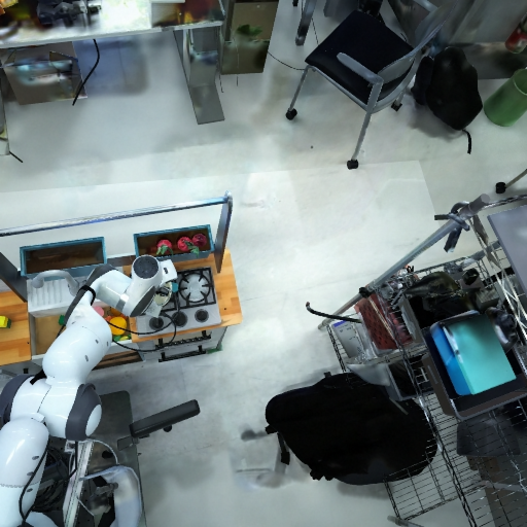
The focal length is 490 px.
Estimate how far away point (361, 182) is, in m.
2.714
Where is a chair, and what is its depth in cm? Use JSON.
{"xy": [353, 57], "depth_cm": 239.1}
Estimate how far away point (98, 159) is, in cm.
250.9
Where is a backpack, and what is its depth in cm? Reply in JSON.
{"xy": [362, 444], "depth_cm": 209.8}
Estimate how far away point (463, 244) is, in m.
2.684
